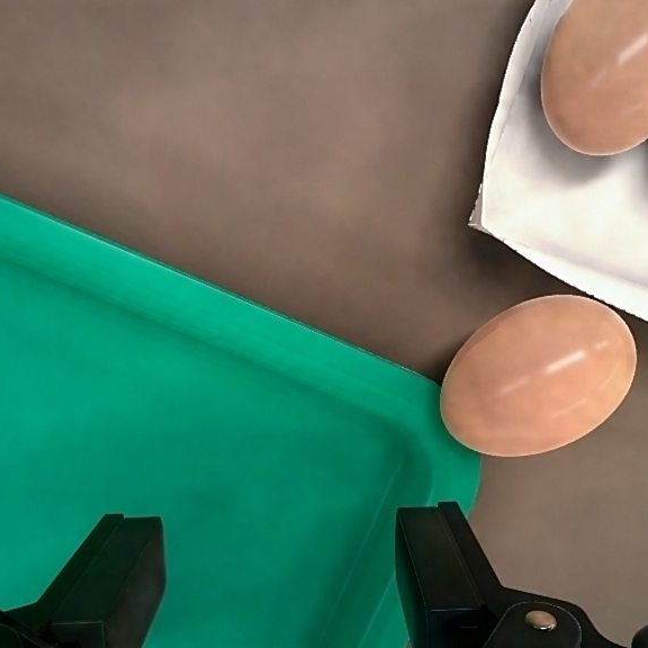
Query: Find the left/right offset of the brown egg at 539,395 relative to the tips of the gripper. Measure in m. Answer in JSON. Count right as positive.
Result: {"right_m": 0.069}
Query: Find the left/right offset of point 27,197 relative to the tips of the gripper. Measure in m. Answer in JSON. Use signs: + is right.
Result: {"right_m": -0.089}
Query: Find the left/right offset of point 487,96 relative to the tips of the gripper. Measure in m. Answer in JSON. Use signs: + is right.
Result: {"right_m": 0.068}
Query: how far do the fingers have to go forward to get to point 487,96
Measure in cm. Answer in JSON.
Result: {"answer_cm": 6.5}
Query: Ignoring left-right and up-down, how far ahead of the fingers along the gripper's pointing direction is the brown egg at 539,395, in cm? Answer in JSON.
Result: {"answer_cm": 0.6}
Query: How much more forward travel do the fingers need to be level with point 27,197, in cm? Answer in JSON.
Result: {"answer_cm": 6.0}
